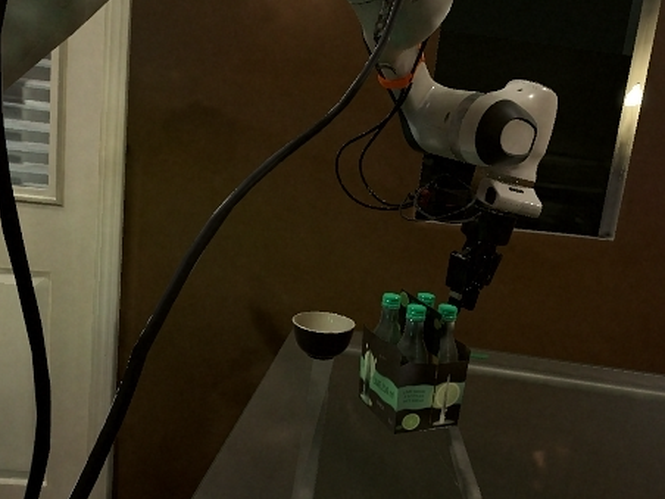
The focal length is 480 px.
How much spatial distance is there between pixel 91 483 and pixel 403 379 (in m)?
0.53

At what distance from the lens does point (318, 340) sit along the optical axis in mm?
827

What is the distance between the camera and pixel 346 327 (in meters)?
0.91

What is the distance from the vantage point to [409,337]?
644 millimetres

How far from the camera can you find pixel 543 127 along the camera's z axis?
0.68 m

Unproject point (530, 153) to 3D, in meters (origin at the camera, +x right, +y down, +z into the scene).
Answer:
(0.281, -0.135, 0.688)

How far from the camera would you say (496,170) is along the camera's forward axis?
0.70m

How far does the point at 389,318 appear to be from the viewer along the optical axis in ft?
2.26

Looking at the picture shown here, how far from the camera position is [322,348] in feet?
2.73

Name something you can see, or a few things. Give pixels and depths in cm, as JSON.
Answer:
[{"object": "green capped bottle", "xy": [408, 343], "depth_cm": 64.3}]

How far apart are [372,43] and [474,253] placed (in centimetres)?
34.3

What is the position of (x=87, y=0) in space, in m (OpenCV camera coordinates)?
(-0.151, -0.154, 0.296)

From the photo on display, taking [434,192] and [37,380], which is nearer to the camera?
[37,380]

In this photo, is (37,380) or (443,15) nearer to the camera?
(37,380)

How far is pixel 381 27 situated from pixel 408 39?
56 mm

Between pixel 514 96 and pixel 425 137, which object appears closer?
pixel 514 96

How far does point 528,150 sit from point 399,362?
0.34 metres

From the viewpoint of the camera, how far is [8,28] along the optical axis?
0.973 feet
